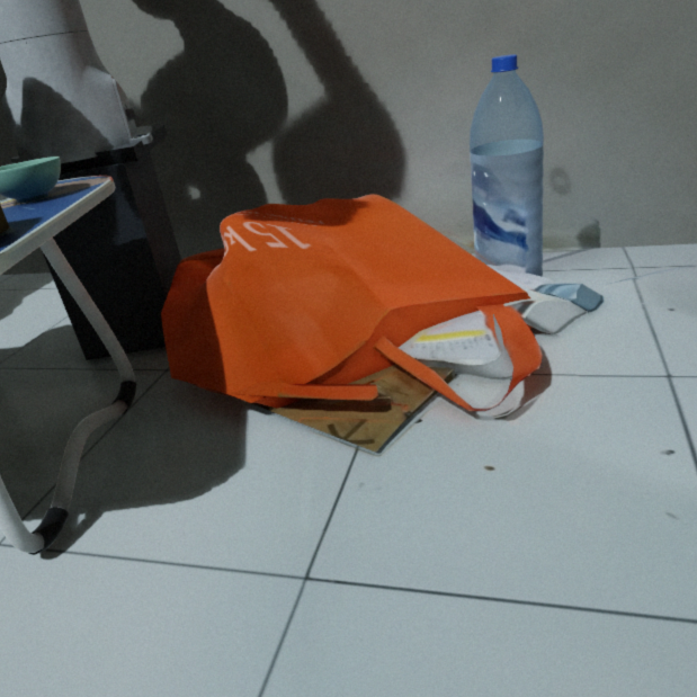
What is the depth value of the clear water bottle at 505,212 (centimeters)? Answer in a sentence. The scene depth at the clear water bottle at 505,212 is 78.5 cm.
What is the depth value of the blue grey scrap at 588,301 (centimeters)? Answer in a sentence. The scene depth at the blue grey scrap at 588,301 is 78.9 cm.
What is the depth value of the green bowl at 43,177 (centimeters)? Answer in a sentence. The scene depth at the green bowl at 43,177 is 59.4 cm.
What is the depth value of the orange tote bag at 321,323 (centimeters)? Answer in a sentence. The scene depth at the orange tote bag at 321,323 is 70.6 cm.
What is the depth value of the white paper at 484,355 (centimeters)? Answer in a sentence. The scene depth at the white paper at 484,355 is 67.4 cm.
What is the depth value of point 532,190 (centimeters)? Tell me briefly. The scene depth at point 532,190 is 77.6 cm.
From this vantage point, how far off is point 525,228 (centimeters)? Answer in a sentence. Seen from the camera, point 525,228 lies at a depth of 79.5 cm.
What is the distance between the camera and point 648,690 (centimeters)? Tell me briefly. Measured from the camera, point 648,690 is 36.3 cm away.
